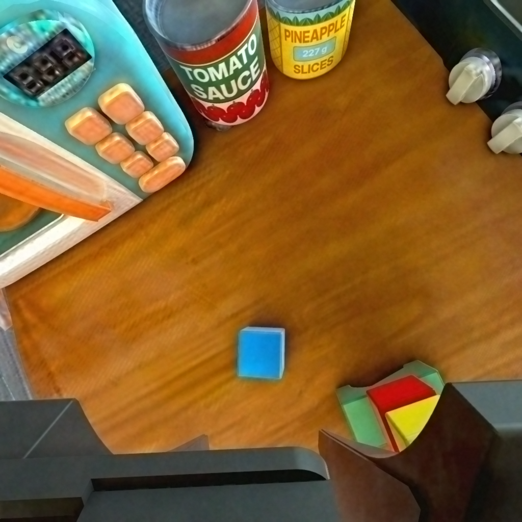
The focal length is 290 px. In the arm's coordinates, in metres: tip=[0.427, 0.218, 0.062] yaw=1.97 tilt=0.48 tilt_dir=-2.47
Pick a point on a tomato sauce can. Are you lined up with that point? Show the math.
Tomato sauce can: pixel (230, 86)
Going straight down, the gripper lands at: (275, 393)
Gap right in the picture: about -0.018 m
Gap up in the picture: about 0.216 m
Picture right, in the arm's axes = (cos(yaw), sin(yaw)) = (cos(1.97), sin(1.97)) = (-0.389, 0.921)
Picture up, in the arm's axes = (-sin(yaw), cos(yaw)) = (-0.921, -0.389)
Move = gap right * picture right + gap up * picture up = -0.018 * (-0.389, 0.921) + 0.216 * (-0.921, -0.389) = (-0.192, -0.101) m
New position = tip + move = (0.427, 0.218) + (-0.192, -0.101) = (0.235, 0.117) m
Length of the move = sqrt((-0.192)^2 + (-0.101)^2) = 0.217 m
Lined up (within 0.02 m)? 0.217 >= 0.02, so no
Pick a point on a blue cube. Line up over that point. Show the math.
Blue cube: pixel (266, 364)
Going straight down, the gripper lands at: (275, 393)
Gap right in the picture: about -0.002 m
Gap up in the picture: about 0.027 m
Picture right, in the arm's axes = (cos(yaw), sin(yaw)) = (cos(1.97), sin(1.97)) = (-0.389, 0.921)
Picture up, in the arm's axes = (-sin(yaw), cos(yaw)) = (-0.921, -0.389)
Move = gap right * picture right + gap up * picture up = -0.002 * (-0.389, 0.921) + 0.027 * (-0.921, -0.389) = (-0.024, -0.012) m
New position = tip + move = (0.427, 0.218) + (-0.024, -0.012) = (0.403, 0.206) m
Length of the move = sqrt((-0.024)^2 + (-0.012)^2) = 0.027 m
Lined up to begin with (within 0.02 m)? 0.027 >= 0.02, so no
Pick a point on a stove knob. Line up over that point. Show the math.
Stove knob: pixel (470, 73)
Going straight down, the gripper lands at: (275, 393)
Gap right in the picture: about 0.143 m
Gap up in the picture: about 0.212 m
Picture right, in the arm's axes = (cos(yaw), sin(yaw)) = (cos(1.97), sin(1.97)) = (-0.389, 0.921)
Picture up, in the arm's axes = (-sin(yaw), cos(yaw)) = (-0.921, -0.389)
Move = gap right * picture right + gap up * picture up = 0.143 * (-0.389, 0.921) + 0.212 * (-0.921, -0.389) = (-0.251, 0.049) m
New position = tip + move = (0.427, 0.218) + (-0.251, 0.049) = (0.176, 0.267) m
Length of the move = sqrt((-0.251)^2 + 0.049^2) = 0.256 m
Lined up to begin with (within 0.02 m)? 0.256 >= 0.02, so no
